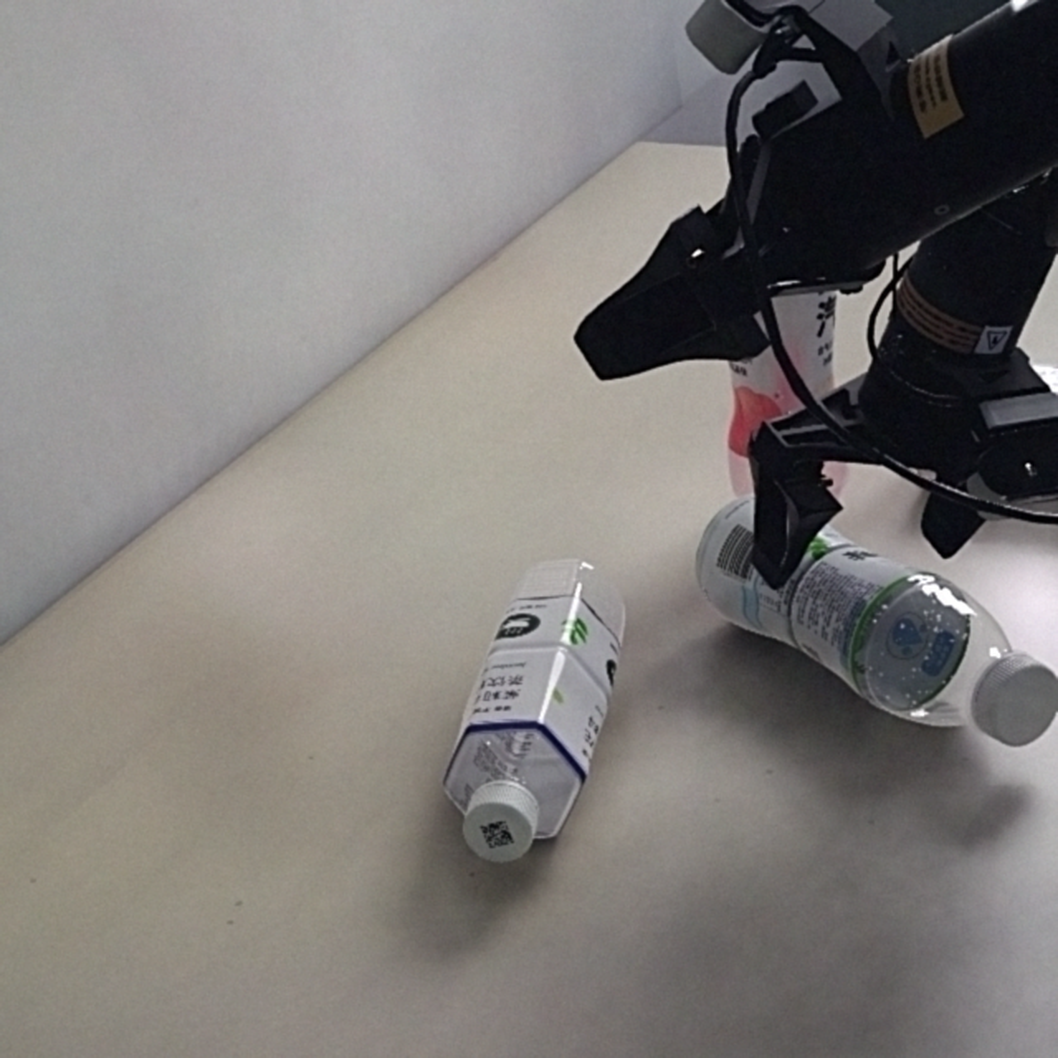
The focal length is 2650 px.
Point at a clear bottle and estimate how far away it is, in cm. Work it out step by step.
Pixel: (931, 632)
Edge pixels: (826, 666), (887, 558)
Size in the image = sqrt((887 - 826)^2 + (666 - 558)^2) = 124 px
Physical size: about 5.8 cm
Depth = focal length * physical size / size in the image = 2650 * 5.8 / 124 = 124.0 cm
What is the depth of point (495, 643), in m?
1.23
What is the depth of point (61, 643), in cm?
142.0
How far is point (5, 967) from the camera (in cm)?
113.9
